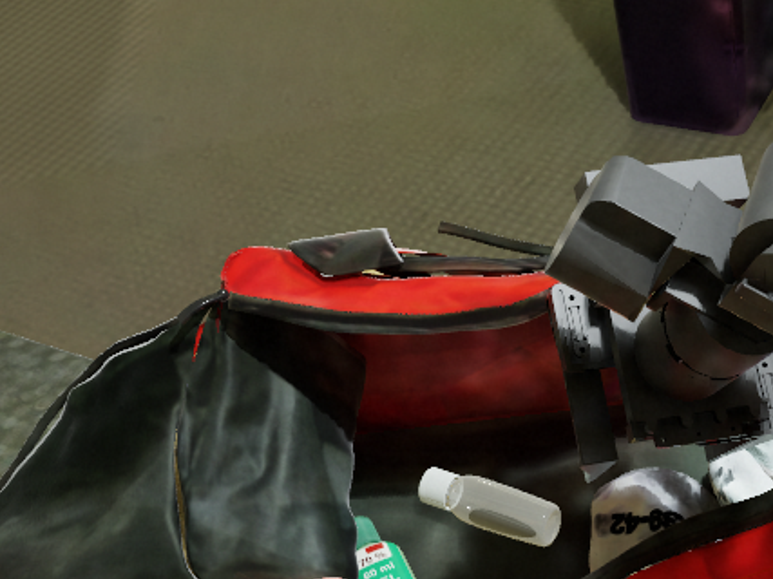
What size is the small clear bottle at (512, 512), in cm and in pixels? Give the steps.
True size ≈ 7.8 cm
Opposite edges: (447, 491), (558, 528)
Size in the image = √((558 − 447)² + (528 − 491)²) = 117 px
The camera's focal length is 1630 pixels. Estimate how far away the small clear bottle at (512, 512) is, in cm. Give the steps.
Distance from the camera = focal length × true size ÷ size in the image = 1630 × 7.8 ÷ 117 = 108.7 cm
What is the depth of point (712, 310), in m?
0.785
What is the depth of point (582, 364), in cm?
89.5
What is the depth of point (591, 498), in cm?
108.9
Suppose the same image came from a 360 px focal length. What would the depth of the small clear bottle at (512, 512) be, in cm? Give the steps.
Distance from the camera = focal length × true size ÷ size in the image = 360 × 7.8 ÷ 117 = 24.0 cm
